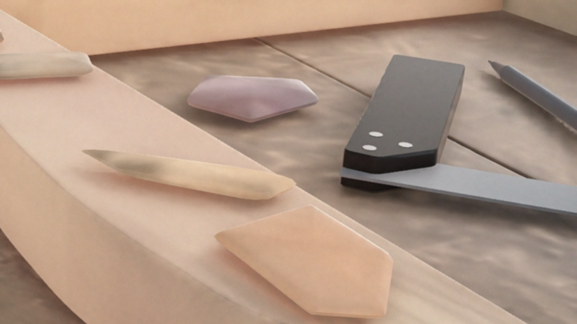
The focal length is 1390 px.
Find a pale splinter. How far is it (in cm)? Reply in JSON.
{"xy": [149, 170], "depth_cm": 35.7}
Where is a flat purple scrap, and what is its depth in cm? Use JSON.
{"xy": [235, 93], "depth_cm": 52.6}
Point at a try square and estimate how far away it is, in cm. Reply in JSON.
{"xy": [418, 90], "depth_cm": 53.3}
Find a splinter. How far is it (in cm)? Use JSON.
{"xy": [17, 64], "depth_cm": 43.2}
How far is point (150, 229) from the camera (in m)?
0.334
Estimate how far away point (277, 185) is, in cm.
35.3
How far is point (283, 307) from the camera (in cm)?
29.9
